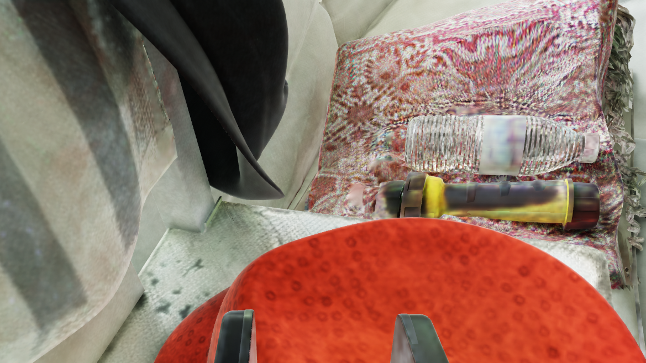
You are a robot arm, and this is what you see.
Please give the three-axis offset from the jaws to pixel <90, 63>. Report lengths in cm. Answer in JSON. Count right and up and forward as positive. -> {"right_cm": -8.6, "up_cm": 4.4, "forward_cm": 11.6}
Where does pixel <74, 341> sit laterally compared with the fingertips, in cm? Answer in JSON. Count right as positive. -> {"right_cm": -12.6}
Ignoring left-right and up-down, how far ahead of the fingers along the tool axis is pixel <74, 341>, in cm? Answer in JSON. -> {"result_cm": 13.7}
What is the current distance between the fingertips and pixel <311, 236>, in cm? Answer in JSON. -> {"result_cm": 10.1}
